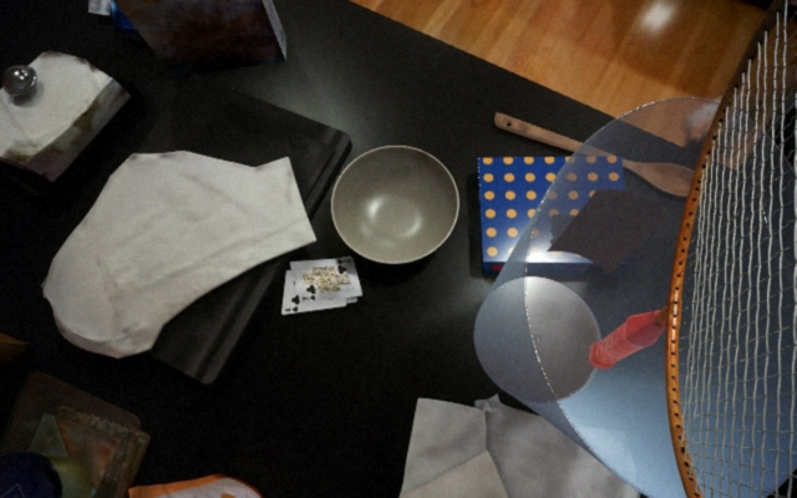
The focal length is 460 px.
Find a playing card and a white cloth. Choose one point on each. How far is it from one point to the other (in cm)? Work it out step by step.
Playing card: pixel (328, 275), depth ≈ 62.0 cm
White cloth: pixel (173, 225), depth ≈ 58.3 cm
Offset across the image ≈ 19.9 cm
Depth offset = 62.0 - 58.3 = 3.7 cm
Total distance = √(offset across the image² + depth offset²) = √(19.9² + 3.7²) = 20.2 cm
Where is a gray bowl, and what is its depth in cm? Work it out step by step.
Pixel: (377, 212)
Opposite edges: (331, 205), (459, 205)
Span in the image = 459 - 331 = 128 px
Actual span ≈ 16.8 cm
Depth = focal length · actual span / span in the image = 460 · 16.8 / 128 = 60.4 cm
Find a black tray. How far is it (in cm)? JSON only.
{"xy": [80, 166], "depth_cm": 68.4}
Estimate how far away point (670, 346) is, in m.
0.320
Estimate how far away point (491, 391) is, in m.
0.579
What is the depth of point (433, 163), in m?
0.621
